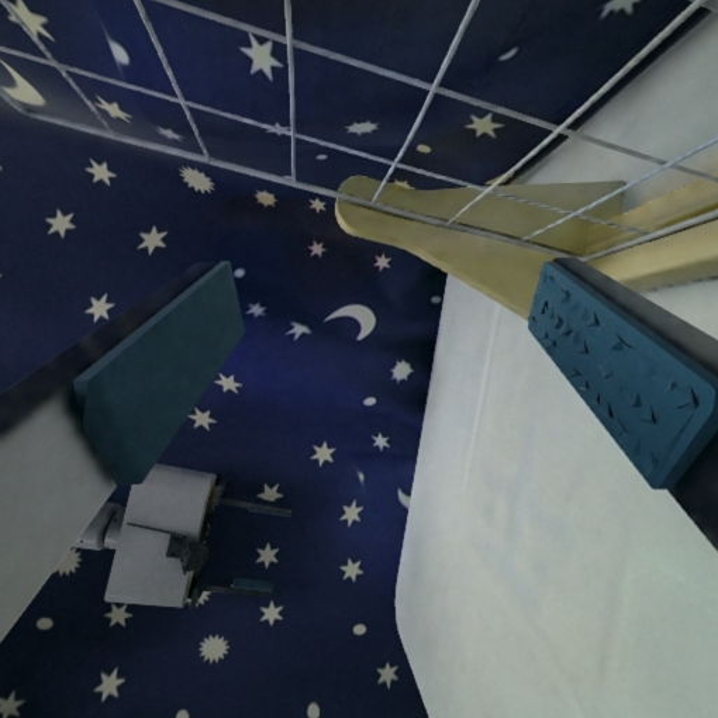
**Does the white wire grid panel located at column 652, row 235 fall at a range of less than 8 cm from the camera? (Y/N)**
N

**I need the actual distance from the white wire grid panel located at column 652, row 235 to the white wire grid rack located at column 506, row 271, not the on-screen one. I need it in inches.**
roughly 3.0 in

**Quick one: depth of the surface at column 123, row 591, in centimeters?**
roughly 42.0 cm

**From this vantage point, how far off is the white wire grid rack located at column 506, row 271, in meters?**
roughly 0.239 m

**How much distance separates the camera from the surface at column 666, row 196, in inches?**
roughly 7.7 in

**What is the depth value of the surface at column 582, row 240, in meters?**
roughly 0.249 m

